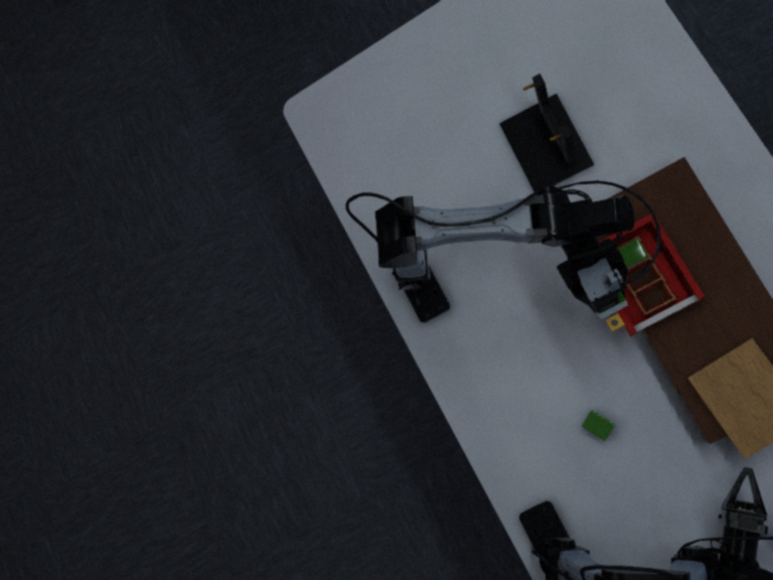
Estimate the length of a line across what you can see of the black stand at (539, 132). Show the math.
Real span ≈ 13.0 cm
Edge pixels: (511, 147), (569, 118)
Apparent span = √((569 - 511)² + (147 - 118)²) = 65 px
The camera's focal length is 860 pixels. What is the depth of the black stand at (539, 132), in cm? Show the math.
Depth = focal length × real span / apparent span = 860 × 13.0 / 65 = 172.0 cm
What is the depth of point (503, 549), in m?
2.395
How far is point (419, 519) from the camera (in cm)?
246.6
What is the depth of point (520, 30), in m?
1.799
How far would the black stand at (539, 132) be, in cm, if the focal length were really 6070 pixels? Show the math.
Depth = focal length × real span / apparent span = 6070 × 13.0 / 65 = 1214.0 cm
